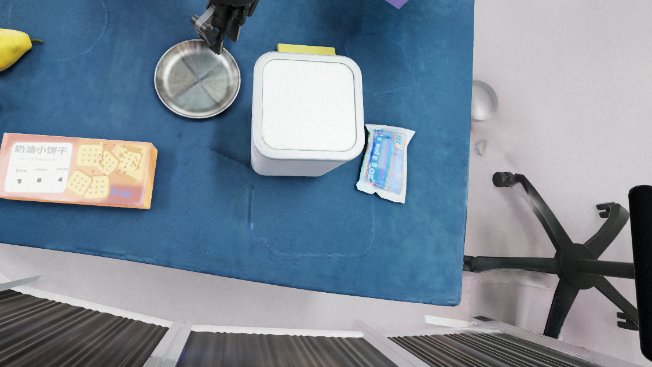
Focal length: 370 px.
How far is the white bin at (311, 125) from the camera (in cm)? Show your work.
Actual size ≈ 14.0 cm
Edge pixels: (251, 113), (363, 115)
Size in the image = √((363 - 251)² + (115 - 113)²) = 112 px
Distance = focal length × actual size / size in the image = 370 × 14.0 / 112 = 46.2 cm
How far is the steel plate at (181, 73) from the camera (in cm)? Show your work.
Actual size ≈ 14.1 cm
Edge pixels: (156, 64), (237, 95)
Size in the image = √((237 - 156)² + (95 - 64)²) = 87 px
Distance = focal length × actual size / size in the image = 370 × 14.1 / 87 = 60.0 cm
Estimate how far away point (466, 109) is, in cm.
67.1
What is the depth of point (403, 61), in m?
0.676
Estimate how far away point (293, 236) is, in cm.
58.2
